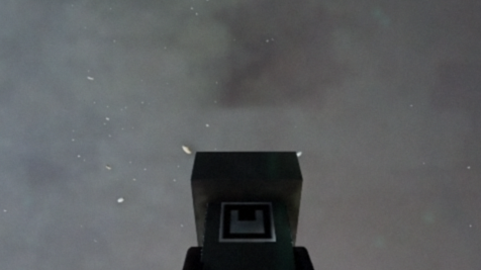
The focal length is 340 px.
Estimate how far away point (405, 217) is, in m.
0.232
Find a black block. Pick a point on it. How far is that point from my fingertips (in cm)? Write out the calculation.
Where the fingertips would meet: pixel (247, 265), depth ≈ 12.1 cm
Black block: pixel (229, 233), depth ≈ 11.6 cm
Ahead = object depth - fingertip depth = 11.6 - 12.1 = -0.5 cm
Right of the fingertips ≈ -0.6 cm
Down from the fingertips ≈ -1.3 cm
Straight-line distance = sqrt(ahead^2 + right^2 + down^2) = sqrt((-0.5)^2 + (-0.6)^2 + (-1.3)^2) = 1.5 cm
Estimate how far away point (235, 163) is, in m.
0.132
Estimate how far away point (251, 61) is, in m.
0.176
